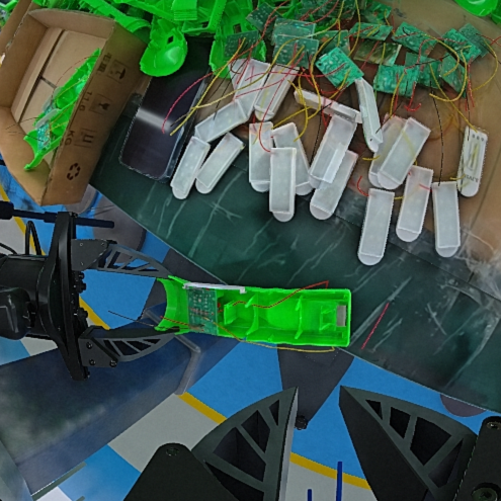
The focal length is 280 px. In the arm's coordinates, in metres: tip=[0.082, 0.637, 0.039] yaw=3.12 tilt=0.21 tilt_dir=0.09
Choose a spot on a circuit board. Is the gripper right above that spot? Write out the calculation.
Circuit board: pixel (484, 47)
Spot straight below the gripper: (331, 330)
Gap right in the picture ≈ 0.154 m
Gap up in the picture ≈ 0.239 m
Picture right, in the arm's axes = (cos(yaw), sin(yaw)) = (cos(3.12), sin(3.12)) = (-1.000, 0.022)
Picture up, in the arm's axes = (-sin(yaw), cos(yaw)) = (-0.022, -1.000)
Move = gap right × picture right + gap up × picture up = 0.154 × (-1.000, 0.022) + 0.239 × (-0.022, -1.000) = (-0.159, -0.236) m
Goal = tip + move = (0.082, 0.637) + (-0.159, -0.236) = (-0.077, 0.401) m
Length of the move = √((-0.159)² + (-0.236)²) = 0.285 m
Lined up (within 0.02 m)? 0.285 ≥ 0.02, so no
